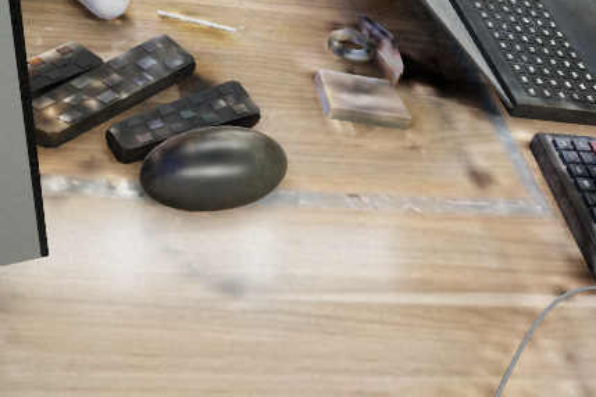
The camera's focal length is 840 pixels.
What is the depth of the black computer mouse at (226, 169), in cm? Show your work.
Physical size: about 11.3 cm
Edges: (140, 169), (287, 169)
Apparent size = 287 - 140 = 147 px
Distance = focal length * physical size / apparent size = 840 * 11.3 / 147 = 64.6 cm
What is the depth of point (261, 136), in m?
0.65
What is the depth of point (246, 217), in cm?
63.1
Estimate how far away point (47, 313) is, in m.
0.52
